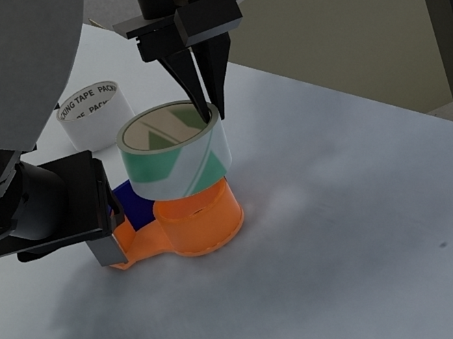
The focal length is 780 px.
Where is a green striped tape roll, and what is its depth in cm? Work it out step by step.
Pixel: (171, 142)
Edges: (124, 167), (225, 133)
Span in the image = sqrt((225 - 124)**2 + (167 - 133)**2) = 107 px
Actual span ~ 8.9 cm
Distance from the camera = focal length * actual span / span in the image = 780 * 8.9 / 107 = 64.9 cm
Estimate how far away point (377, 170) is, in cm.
67.7
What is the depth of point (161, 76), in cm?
101.2
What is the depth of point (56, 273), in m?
0.750
